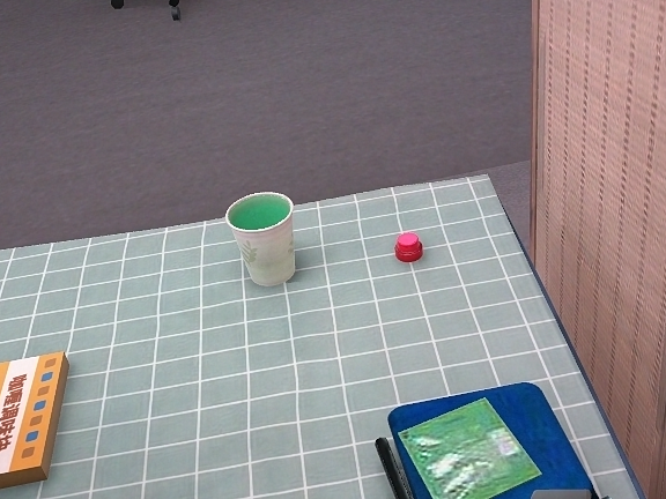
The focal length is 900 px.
> Okay, the green rectangle at x=444, y=449 versus the point at x=601, y=243: which one's closer to the camera?
green rectangle at x=444, y=449
> I want to know how far the point at x=236, y=463 is from the camera. In centimetres, please. Number only.
80.9
> Which is farther away in this picture, the blue case at x=528, y=408 or the white cup at x=264, y=226?
white cup
> The green rectangle at x=444, y=449 and the white cup at x=264, y=226: distance in centimetres? Number only.
38.8
> What's the depth of the point at x=258, y=284 in this frame in centimetres? Number only.
101.2
> Which one is farther, camera-wise: the point at x=10, y=337 or the point at x=116, y=463?
point at x=10, y=337
